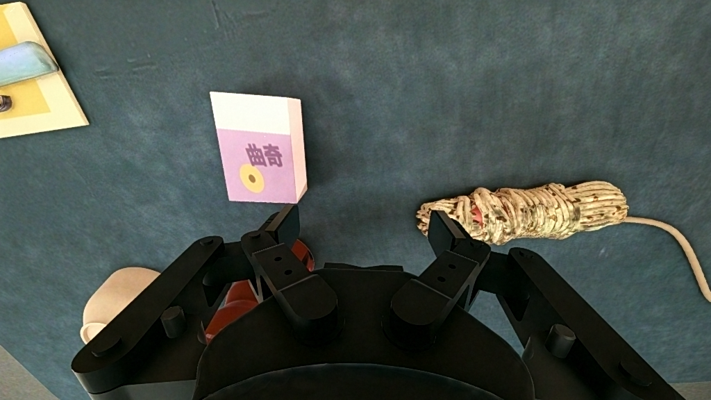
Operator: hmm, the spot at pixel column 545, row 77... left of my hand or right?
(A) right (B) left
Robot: (A) right
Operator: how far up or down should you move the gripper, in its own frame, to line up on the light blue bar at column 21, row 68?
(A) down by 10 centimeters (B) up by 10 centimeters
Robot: (B) up by 10 centimeters
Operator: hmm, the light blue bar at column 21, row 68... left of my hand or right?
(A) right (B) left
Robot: (B) left
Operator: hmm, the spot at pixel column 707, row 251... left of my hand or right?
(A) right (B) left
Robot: (A) right
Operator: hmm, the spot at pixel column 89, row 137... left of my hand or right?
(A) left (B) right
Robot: (A) left
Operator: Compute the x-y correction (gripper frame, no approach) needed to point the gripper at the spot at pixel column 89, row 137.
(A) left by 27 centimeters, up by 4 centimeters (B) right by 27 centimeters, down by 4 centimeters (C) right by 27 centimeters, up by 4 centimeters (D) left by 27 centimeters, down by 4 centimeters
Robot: (A) left by 27 centimeters, up by 4 centimeters
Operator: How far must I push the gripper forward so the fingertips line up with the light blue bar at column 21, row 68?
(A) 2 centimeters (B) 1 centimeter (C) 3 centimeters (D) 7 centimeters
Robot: (D) 7 centimeters
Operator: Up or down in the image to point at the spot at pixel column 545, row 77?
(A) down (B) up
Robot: (B) up
